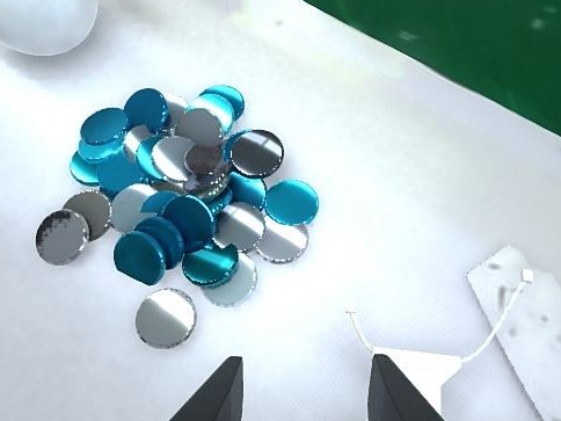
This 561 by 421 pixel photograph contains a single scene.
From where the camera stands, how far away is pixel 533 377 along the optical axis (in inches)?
8.28

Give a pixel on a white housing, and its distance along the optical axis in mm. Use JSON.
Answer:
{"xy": [37, 14], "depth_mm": 270}

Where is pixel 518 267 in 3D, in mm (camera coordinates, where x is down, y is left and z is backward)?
(26, -111, -233)

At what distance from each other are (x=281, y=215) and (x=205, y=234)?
0.04 metres

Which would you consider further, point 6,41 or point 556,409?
point 6,41

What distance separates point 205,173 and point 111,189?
0.05 metres

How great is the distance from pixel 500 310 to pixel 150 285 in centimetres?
16.1

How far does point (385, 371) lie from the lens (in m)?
0.10

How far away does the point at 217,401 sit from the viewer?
0.288 ft

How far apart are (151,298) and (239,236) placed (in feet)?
0.16

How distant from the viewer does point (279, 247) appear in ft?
0.80

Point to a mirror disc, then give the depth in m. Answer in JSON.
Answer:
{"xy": [289, 194], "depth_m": 0.256}

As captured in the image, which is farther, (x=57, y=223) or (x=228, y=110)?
(x=228, y=110)

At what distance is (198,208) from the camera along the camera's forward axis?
24.0cm

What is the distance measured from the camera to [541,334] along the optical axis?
21.9 centimetres

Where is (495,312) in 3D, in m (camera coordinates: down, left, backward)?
(0.046, -0.096, -0.224)

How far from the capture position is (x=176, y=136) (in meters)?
0.27

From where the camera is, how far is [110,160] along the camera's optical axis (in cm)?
26.8

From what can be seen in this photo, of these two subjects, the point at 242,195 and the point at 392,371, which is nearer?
the point at 392,371
